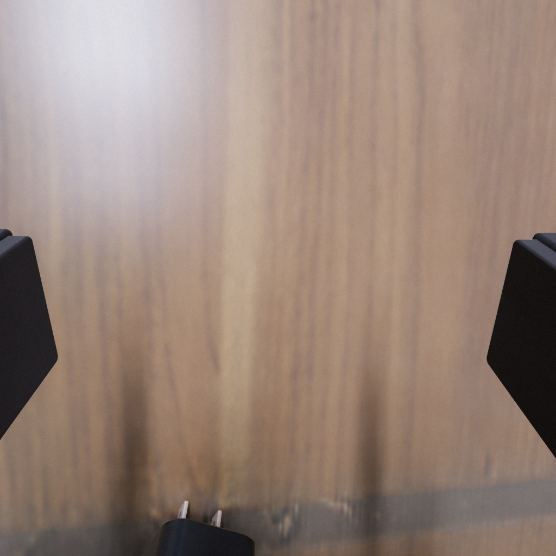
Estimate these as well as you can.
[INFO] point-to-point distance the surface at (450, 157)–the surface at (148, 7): 116 millimetres
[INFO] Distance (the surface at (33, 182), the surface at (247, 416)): 106 millimetres
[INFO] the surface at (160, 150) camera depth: 153 millimetres
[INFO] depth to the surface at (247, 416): 169 millimetres
